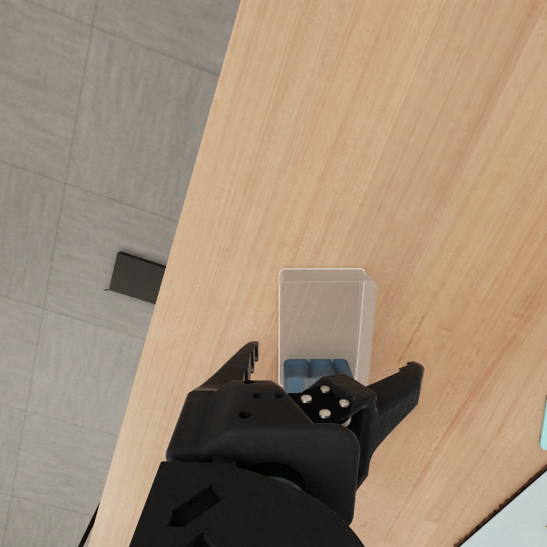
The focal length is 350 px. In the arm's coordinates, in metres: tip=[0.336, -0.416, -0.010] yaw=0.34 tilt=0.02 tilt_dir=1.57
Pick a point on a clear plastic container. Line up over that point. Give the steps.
Clear plastic container: at (310, 305)
Where the gripper would land: (283, 329)
Gap right in the picture: about 0.017 m
Gap up in the picture: about 0.017 m
Picture right, in the arm's axes = (cos(yaw), sin(yaw)) = (cos(0.34), sin(0.34)) = (0.943, 0.333)
Picture up, in the arm's axes = (-sin(yaw), cos(yaw)) = (-0.333, 0.943)
Move = gap right * picture right + gap up * picture up = 0.017 * (0.943, 0.333) + 0.017 * (-0.333, 0.943) = (0.010, 0.022) m
Target = tip + move = (0.336, -0.416) + (0.010, 0.022) = (0.346, -0.394) m
Length of the move = sqrt(0.010^2 + 0.022^2) = 0.024 m
Already lined up (within 0.02 m)? 0.024 >= 0.02, so no
